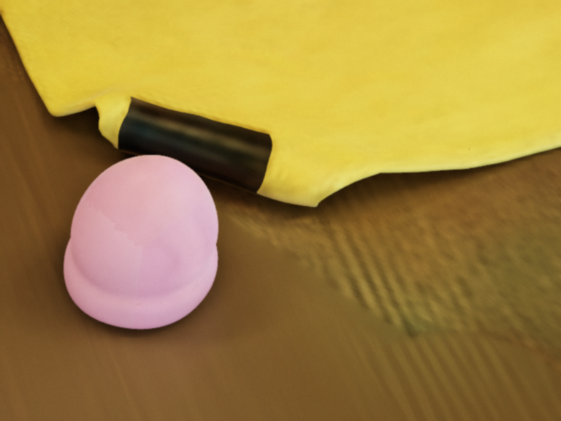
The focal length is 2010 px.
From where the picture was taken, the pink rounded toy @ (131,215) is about 53.6 cm away.
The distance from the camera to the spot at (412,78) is 62.6 cm.
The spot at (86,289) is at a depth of 55.0 cm.
